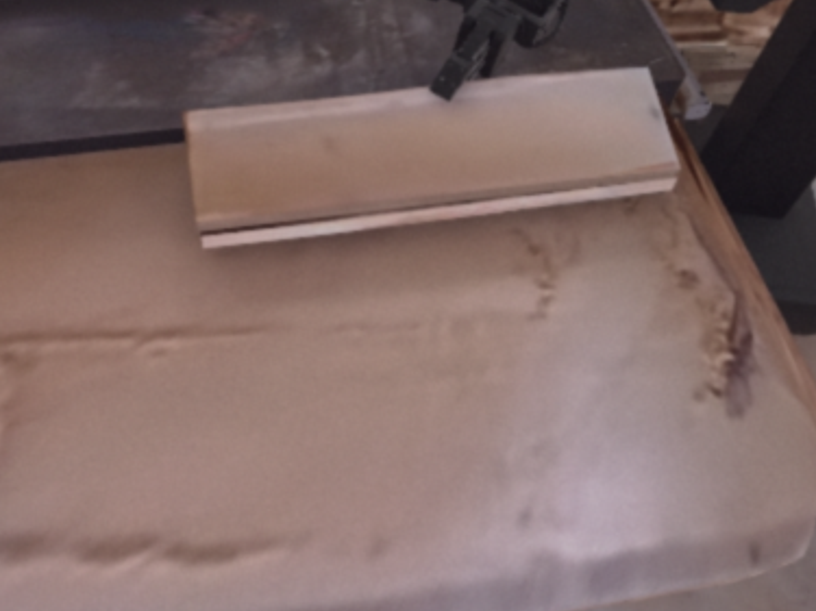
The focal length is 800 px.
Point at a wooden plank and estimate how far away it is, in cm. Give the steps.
Location: (592, 114)
Endpoints: (189, 171), (665, 118)
Apparent size = √((665 − 189)² + (171 − 118)²) = 479 px
Actual size ≈ 53.2 cm
Depth = focal length × actual size / apparent size = 800 × 53.2 / 479 = 88.9 cm
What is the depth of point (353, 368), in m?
0.789
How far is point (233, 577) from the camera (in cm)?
67.4
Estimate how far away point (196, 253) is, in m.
0.868
